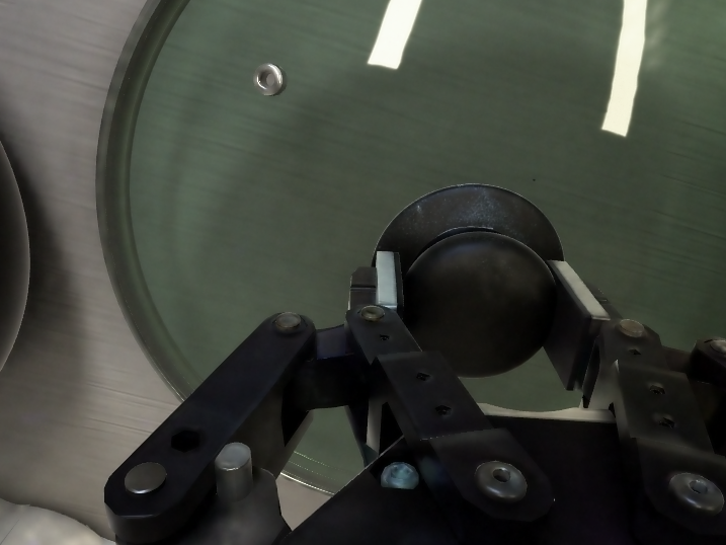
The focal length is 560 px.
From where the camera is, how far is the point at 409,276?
15.1cm

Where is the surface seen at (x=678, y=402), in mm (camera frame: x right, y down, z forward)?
(54, 22, 95)

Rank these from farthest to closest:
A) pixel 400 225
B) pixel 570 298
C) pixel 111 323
1. pixel 111 323
2. pixel 400 225
3. pixel 570 298

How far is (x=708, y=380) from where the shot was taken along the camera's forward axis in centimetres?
11.9

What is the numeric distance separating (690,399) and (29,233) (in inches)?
10.11

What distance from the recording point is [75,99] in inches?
8.76

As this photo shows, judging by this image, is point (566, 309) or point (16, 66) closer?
point (566, 309)

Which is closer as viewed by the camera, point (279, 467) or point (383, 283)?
point (279, 467)

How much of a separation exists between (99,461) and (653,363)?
11.33 inches

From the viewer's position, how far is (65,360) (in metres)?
0.274

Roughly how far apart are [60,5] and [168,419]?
18.9 cm

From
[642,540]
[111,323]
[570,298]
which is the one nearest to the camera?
[642,540]

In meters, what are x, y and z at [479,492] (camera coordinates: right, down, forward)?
(0.015, 0.028, 0.071)

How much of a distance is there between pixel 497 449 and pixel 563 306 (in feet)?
0.256

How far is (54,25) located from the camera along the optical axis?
0.694 ft

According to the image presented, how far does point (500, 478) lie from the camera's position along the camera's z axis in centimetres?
7.3

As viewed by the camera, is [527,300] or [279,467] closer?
[279,467]

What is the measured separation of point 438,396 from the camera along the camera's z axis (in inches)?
3.64

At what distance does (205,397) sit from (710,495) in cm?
7.6

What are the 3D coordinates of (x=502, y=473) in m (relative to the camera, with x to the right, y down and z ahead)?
(0.018, 0.026, 0.073)

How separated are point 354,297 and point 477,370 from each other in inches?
1.69

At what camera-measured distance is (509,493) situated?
6.9 cm

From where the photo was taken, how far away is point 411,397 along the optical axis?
0.092m
